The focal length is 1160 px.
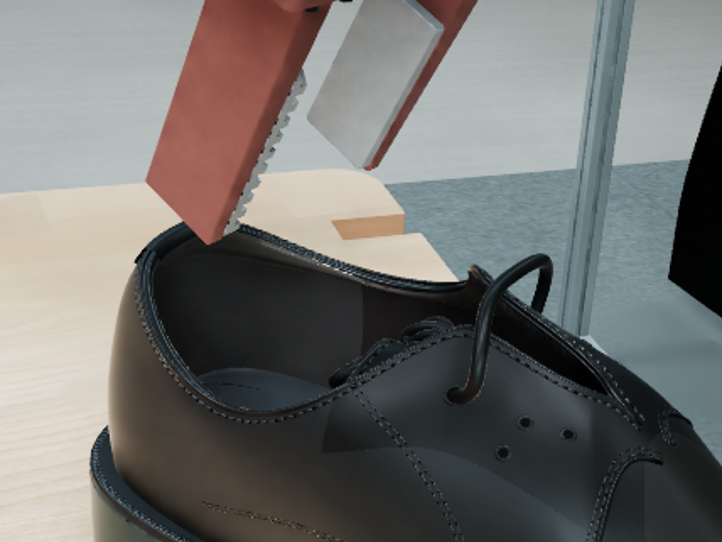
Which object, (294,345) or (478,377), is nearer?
(478,377)

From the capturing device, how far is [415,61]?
24.0 cm

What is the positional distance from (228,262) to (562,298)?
59.50 inches

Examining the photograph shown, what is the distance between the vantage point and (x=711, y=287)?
194.0 centimetres

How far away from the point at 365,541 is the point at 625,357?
5.489ft

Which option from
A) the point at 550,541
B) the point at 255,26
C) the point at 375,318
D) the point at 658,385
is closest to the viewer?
the point at 255,26

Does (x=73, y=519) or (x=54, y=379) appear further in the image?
(x=54, y=379)

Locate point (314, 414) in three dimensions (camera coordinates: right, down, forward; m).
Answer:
(-0.010, 0.032, 0.264)

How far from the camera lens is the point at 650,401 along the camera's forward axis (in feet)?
0.88

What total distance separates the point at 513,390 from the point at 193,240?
0.12 m

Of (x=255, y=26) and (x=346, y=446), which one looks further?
(x=346, y=446)

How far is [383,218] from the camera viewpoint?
579 millimetres

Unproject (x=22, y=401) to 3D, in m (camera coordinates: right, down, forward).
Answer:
(-0.120, 0.046, 0.426)

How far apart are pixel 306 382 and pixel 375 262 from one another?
0.17 meters

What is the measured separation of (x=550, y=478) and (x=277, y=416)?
64mm

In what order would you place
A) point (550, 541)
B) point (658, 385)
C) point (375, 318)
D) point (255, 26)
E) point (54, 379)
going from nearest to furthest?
point (255, 26) → point (550, 541) → point (375, 318) → point (54, 379) → point (658, 385)

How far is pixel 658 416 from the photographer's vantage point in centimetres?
26.4

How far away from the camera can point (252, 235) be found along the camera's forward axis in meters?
0.34

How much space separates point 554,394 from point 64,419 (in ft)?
0.72

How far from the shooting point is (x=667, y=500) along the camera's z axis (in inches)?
9.82

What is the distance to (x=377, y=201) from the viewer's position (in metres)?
0.59

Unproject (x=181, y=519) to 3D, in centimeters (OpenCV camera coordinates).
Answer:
(-4.8, 6.6, 31.5)

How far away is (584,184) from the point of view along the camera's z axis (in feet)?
5.58
